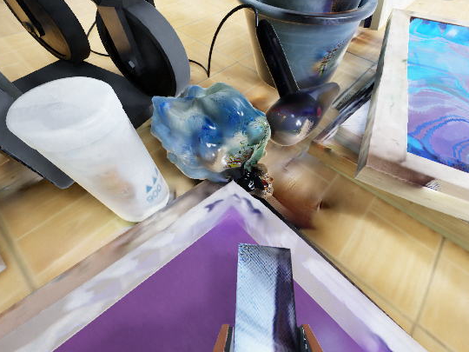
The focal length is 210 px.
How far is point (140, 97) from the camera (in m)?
0.48
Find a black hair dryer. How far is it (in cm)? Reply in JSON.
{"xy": [287, 131], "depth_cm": 37.6}
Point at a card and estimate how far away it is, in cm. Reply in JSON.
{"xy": [256, 305], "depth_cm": 14.6}
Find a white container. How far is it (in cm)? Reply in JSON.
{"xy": [137, 181], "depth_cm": 26.9}
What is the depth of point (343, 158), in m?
0.35
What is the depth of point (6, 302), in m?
0.27
